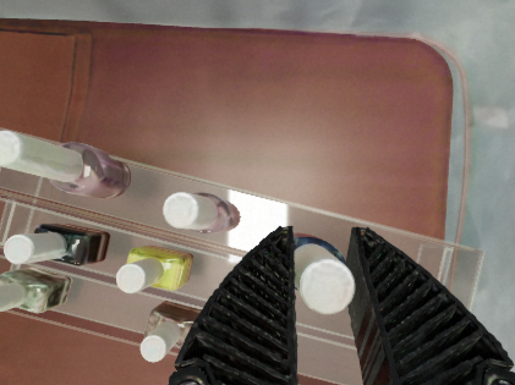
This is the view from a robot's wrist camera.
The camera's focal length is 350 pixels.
Left/right offset of the mauve nail polish bottle seen at column 116, row 172 with respect to the end effector?
A: 0.107 meters left B: 0.107 meters right
Answer:
A
How far is the pale green nail polish bottle seen at column 39, row 296 from where the fingertips are?
A: 0.353 meters B: 0.219 meters
Answer:
B
How much approach distance remains between the fingertips and the mauve nail polish bottle seen at column 116, row 172?
A: 0.093 meters B: 0.030 meters C: 0.053 meters
Answer:
A
